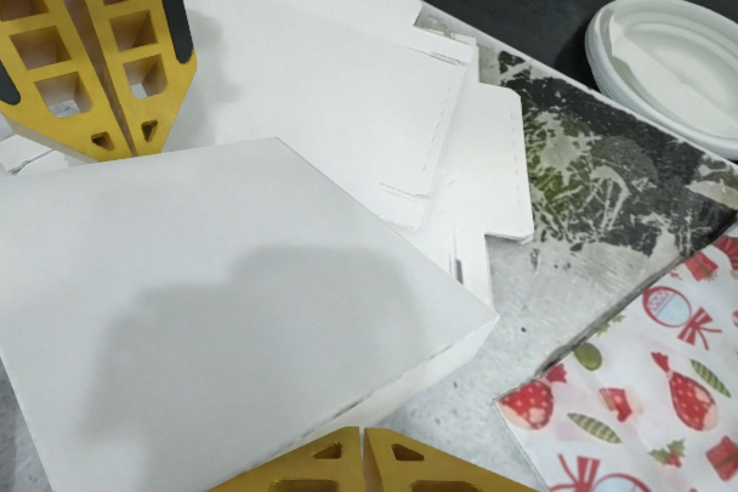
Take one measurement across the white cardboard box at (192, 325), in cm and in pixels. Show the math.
Actual size ≈ 9.9 cm
Edges: (14, 394), (408, 242)
Apparent size = √((408 - 14)² + (394 - 242)²) = 422 px
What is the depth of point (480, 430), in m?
0.180
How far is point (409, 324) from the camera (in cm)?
10.9
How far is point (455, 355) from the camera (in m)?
0.114
